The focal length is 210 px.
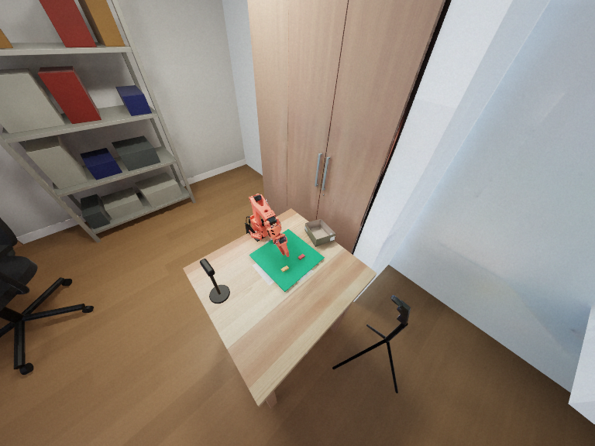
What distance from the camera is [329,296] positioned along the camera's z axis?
0.85 metres

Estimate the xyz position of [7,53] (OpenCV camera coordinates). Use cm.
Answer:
(-158.2, -92.7, 112.3)

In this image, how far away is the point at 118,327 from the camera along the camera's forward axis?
4.628 feet

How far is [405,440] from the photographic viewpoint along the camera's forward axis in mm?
1082

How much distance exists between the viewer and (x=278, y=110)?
121.8 cm

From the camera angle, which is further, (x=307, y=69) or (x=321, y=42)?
(x=307, y=69)

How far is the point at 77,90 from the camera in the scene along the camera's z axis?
1403mm

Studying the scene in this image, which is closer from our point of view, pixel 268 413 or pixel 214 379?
pixel 268 413

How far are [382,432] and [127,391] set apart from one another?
143.2 centimetres

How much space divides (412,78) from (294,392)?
1606mm

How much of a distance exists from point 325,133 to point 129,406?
5.925ft

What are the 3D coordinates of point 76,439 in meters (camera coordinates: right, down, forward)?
(-1.112, 1.088, 1.035)

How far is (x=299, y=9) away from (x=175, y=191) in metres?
1.96

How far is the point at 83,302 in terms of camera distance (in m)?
1.52

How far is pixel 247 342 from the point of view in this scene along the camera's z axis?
718 millimetres

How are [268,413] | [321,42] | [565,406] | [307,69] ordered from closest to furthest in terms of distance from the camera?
[321,42]
[307,69]
[268,413]
[565,406]

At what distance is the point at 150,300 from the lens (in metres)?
1.55
